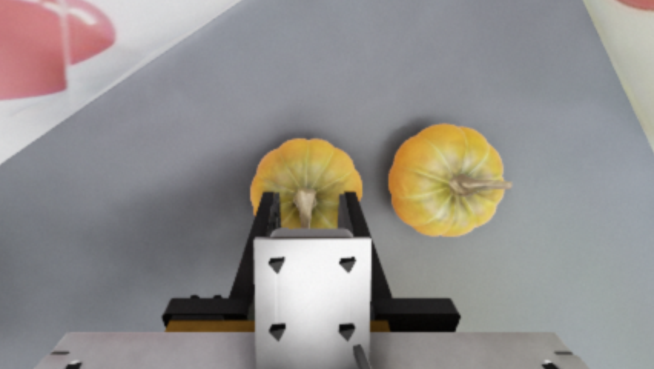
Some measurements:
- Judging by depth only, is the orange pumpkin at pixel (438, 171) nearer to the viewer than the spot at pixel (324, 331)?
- nope
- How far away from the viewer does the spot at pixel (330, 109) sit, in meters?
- That's 0.24 m.
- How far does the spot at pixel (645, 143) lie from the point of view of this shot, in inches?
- 10 in from the camera.
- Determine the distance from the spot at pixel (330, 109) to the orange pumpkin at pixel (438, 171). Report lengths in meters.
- Approximately 0.10 m.
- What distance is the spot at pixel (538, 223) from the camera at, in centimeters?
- Roughly 26 cm from the viewpoint.
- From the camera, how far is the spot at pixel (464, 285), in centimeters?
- Maybe 26 cm.
